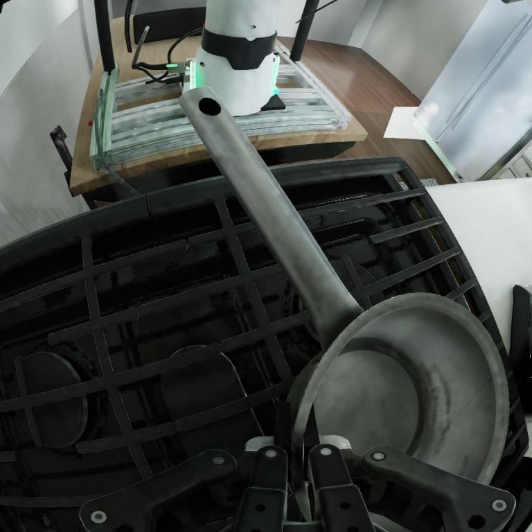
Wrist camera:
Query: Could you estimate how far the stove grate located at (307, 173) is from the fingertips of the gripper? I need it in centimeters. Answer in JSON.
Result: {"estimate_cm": 26.5}
